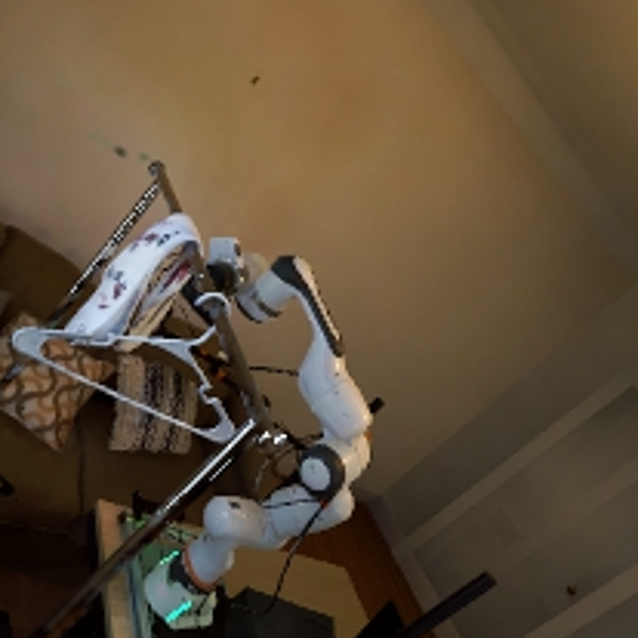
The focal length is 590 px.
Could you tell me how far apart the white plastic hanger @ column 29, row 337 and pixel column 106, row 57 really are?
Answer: About 1.8 m.
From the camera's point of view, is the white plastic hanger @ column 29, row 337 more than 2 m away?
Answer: No.
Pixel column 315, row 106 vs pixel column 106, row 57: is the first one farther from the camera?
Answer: Yes.
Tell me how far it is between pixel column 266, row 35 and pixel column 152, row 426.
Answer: About 1.7 m.
